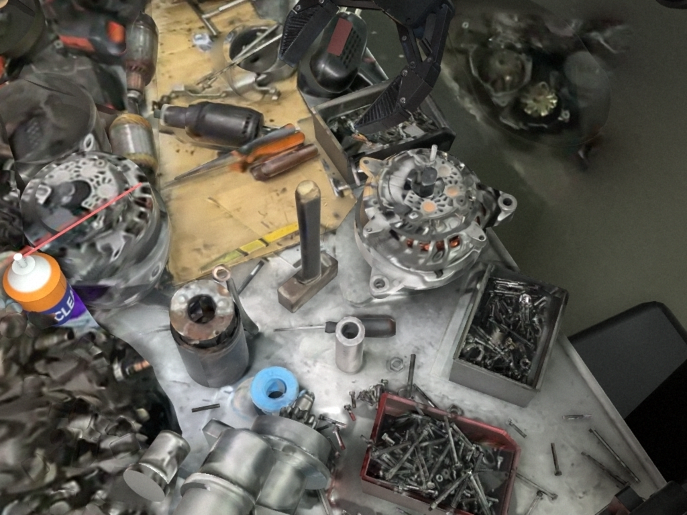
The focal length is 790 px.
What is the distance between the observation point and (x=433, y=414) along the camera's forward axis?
855 millimetres

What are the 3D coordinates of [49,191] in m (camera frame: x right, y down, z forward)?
(-0.320, -0.072, 0.864)

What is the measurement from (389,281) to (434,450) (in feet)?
0.656

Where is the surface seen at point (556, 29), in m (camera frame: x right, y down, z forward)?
(0.600, -0.644, 2.231)

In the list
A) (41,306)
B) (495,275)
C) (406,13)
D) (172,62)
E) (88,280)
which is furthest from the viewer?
(172,62)

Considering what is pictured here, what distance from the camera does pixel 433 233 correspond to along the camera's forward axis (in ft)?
2.829

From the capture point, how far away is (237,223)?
1033 mm

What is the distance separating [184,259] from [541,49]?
1487 millimetres

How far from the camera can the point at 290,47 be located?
29.60 inches

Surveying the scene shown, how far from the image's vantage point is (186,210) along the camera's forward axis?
104.1cm

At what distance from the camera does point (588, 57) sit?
86.47 inches

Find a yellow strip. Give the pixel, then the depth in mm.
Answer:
(269, 238), 1017 mm

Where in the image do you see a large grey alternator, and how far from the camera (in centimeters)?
(412, 204), 86.6 centimeters

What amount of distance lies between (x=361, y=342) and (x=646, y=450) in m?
0.847

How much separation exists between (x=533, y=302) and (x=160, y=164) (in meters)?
0.526

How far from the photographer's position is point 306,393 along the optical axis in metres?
0.861

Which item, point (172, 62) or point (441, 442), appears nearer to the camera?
point (441, 442)

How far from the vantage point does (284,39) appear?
0.754 m

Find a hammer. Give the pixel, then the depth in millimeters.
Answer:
(292, 293), 951 millimeters

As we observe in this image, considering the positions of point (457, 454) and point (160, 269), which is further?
point (160, 269)
